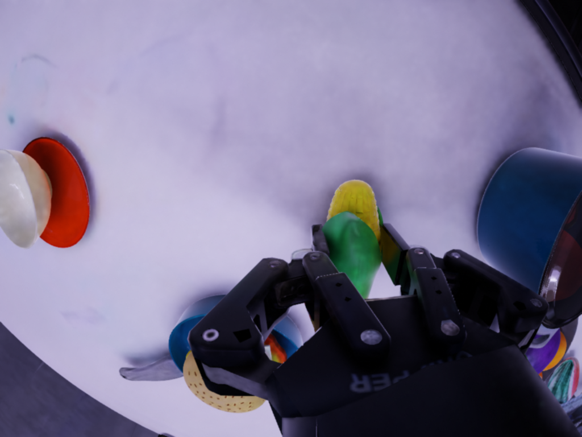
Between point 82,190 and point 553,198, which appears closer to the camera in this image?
point 553,198

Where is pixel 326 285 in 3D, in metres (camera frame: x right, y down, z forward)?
(0.012, 0.024, 0.095)

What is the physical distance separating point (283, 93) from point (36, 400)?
103.9cm

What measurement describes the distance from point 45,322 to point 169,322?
0.686 ft

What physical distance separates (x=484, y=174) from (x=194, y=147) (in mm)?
202

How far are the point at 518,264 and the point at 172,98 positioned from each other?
236mm

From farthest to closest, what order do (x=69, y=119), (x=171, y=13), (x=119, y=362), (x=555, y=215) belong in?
(x=119, y=362), (x=69, y=119), (x=171, y=13), (x=555, y=215)

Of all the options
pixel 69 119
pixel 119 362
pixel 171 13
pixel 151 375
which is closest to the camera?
pixel 171 13

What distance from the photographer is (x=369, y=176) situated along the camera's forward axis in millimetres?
170

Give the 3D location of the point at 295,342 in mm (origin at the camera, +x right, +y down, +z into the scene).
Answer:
(3, 90, 189)

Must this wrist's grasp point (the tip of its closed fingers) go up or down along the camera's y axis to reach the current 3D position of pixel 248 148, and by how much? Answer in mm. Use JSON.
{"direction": "up", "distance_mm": 55}

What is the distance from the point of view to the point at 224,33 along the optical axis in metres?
0.139

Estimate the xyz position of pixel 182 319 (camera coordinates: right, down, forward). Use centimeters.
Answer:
(-8.0, 7.5, 18.7)

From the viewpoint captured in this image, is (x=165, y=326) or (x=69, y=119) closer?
(x=69, y=119)

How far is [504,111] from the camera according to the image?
0.487 feet

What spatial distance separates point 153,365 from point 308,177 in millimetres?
221

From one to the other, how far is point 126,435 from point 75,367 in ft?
1.973

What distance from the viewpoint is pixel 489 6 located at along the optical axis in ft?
0.394

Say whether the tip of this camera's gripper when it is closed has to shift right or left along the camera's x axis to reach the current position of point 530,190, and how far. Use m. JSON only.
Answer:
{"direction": "right", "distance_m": 0.105}

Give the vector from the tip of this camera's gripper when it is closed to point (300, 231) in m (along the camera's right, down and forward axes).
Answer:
(-0.031, -0.003, 0.014)

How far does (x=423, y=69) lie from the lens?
0.470ft

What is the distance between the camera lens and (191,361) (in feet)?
0.544

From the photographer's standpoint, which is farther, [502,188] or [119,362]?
[119,362]

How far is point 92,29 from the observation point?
0.131 meters

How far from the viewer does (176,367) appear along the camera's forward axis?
217 millimetres

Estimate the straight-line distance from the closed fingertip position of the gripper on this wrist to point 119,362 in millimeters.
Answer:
294

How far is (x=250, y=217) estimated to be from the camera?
7.15 inches
